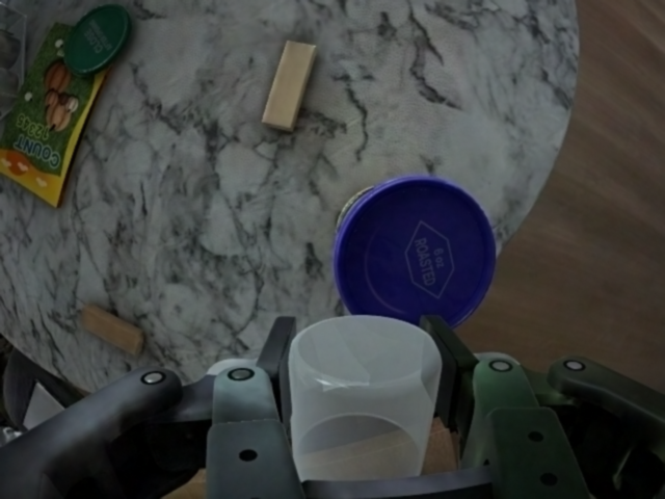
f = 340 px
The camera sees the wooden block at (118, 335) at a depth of 28.7 cm.
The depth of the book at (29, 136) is 25.6 cm.
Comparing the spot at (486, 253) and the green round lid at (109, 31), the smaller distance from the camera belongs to the spot at (486, 253).
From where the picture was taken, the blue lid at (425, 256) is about 16.5 cm away.
